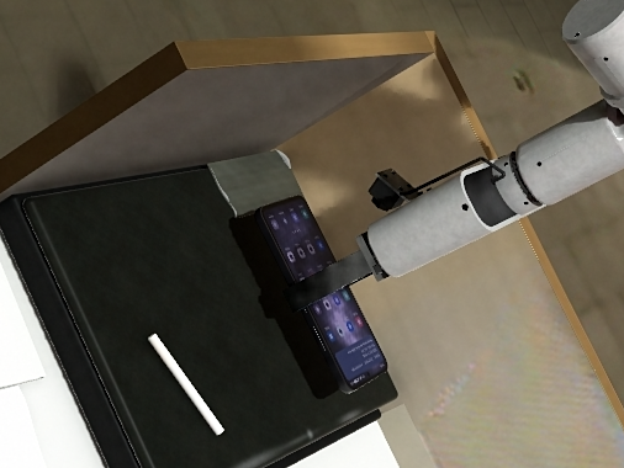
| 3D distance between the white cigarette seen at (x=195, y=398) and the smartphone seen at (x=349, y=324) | 18.6 centimeters |
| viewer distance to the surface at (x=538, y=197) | 107.4 centimeters |
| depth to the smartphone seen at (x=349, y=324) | 119.9 centimeters |
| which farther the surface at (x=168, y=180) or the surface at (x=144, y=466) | the surface at (x=168, y=180) |
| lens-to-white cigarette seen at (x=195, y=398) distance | 106.1 centimeters |
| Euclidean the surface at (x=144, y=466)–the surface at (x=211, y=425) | 7.9 centimeters |
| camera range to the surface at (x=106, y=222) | 107.8 centimeters |
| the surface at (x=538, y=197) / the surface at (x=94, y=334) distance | 33.6 centimeters |
